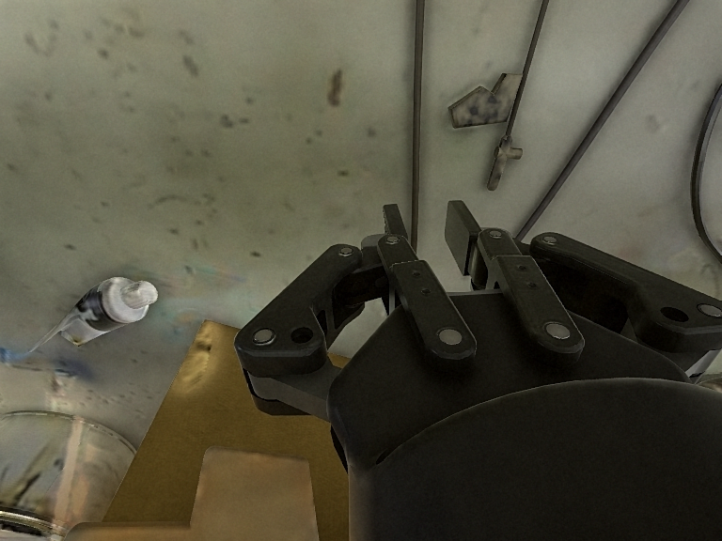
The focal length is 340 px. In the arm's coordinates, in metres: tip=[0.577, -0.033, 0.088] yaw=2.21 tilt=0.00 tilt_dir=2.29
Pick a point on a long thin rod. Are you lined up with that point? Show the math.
Long thin rod: at (415, 175)
Going straight down, the gripper lands at: (404, 182)
Error right in the image: about 0.005 m
Error up in the image: about 0.007 m
Image right, in the arm's axes = (cos(yaw), sin(yaw)) = (cos(2.21), sin(2.21)) = (-0.597, 0.803)
Image up, in the arm's axes = (-sin(yaw), cos(yaw)) = (-0.803, -0.597)
Move = error right * image right + error up * image up = 0.005 * (-0.597, 0.803) + 0.007 * (-0.803, -0.597) = (-0.009, 0.000) m
Goal = tip + move = (0.577, -0.033) + (-0.009, 0.000) = (0.568, -0.033) m
Distance to move = sqrt((-0.009)^2 + 0.000^2) = 0.009 m
Lined up (within 0.02 m)? 0.009 < 0.02, so yes
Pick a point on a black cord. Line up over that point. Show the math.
Black cord: at (707, 129)
Going straight down, the gripper lands at: (404, 182)
Error right in the image: about 0.181 m
Error up in the image: about 0.025 m
Image right, in the arm's axes = (cos(yaw), sin(yaw)) = (cos(2.21), sin(2.21)) = (-0.597, 0.803)
Image up, in the arm's axes = (-sin(yaw), cos(yaw)) = (-0.803, -0.597)
Move = error right * image right + error up * image up = 0.181 * (-0.597, 0.803) + 0.025 * (-0.803, -0.597) = (-0.128, 0.130) m
Goal = tip + move = (0.577, -0.033) + (-0.128, 0.130) = (0.449, 0.097) m
Distance to move = sqrt((-0.128)^2 + 0.130^2) = 0.182 m
Lined up before the move (within 0.02 m)? 0.182 >= 0.02, so no
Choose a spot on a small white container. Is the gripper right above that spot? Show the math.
Small white container: at (89, 317)
Going straight down, the gripper lands at: (404, 182)
Error right in the image: about -0.222 m
Error up in the image: about -0.072 m
Image right, in the arm's axes = (cos(yaw), sin(yaw)) = (cos(2.21), sin(2.21)) = (-0.597, 0.803)
Image up, in the arm's axes = (-sin(yaw), cos(yaw)) = (-0.803, -0.597)
Move = error right * image right + error up * image up = -0.222 * (-0.597, 0.803) + (-0.072) * (-0.803, -0.597) = (0.190, -0.135) m
Goal = tip + move = (0.577, -0.033) + (0.190, -0.135) = (0.767, -0.168) m
Distance to move = sqrt(0.190^2 + (-0.135)^2) = 0.233 m
Lined up (within 0.02 m)? 0.233 >= 0.02, so no
